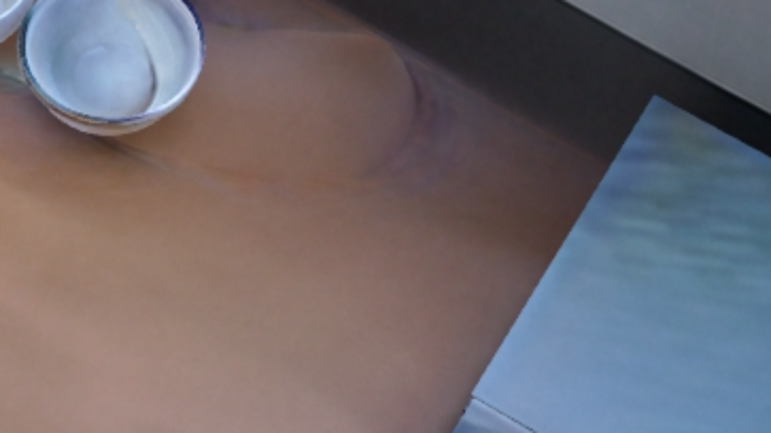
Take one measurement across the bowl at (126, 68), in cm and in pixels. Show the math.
Physical size ≈ 11.9 cm
Opposite edges: (21, 46), (205, 46)
Size in pixels = 205 − 21 = 184 px
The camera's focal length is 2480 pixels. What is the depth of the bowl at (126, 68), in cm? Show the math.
Distance from the camera = focal length × physical size ÷ size in pixels = 2480 × 11.9 ÷ 184 = 160.4 cm
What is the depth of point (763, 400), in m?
1.35
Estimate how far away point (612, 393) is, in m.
1.34
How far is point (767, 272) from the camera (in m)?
1.39
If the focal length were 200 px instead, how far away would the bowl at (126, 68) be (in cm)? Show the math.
Distance from the camera = focal length × physical size ÷ size in pixels = 200 × 11.9 ÷ 184 = 12.9 cm
